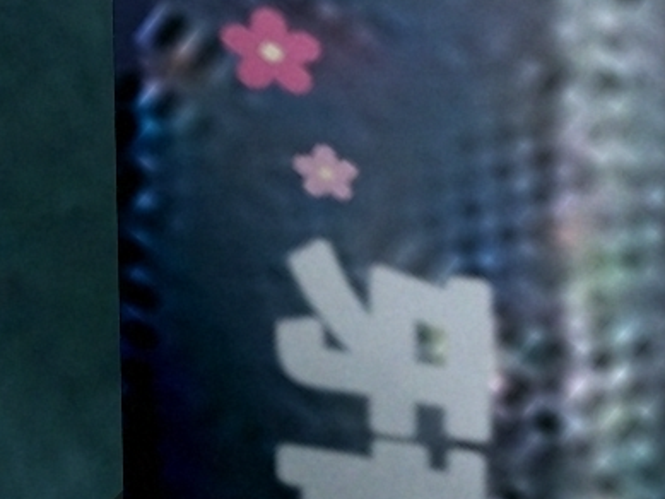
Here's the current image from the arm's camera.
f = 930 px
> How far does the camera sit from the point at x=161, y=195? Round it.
About 0.09 metres
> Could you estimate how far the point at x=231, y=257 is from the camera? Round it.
About 0.09 metres
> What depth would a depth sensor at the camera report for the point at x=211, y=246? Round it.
About 0.09 metres
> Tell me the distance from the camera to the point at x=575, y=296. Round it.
About 0.09 metres
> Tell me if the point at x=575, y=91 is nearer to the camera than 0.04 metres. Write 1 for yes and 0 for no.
0
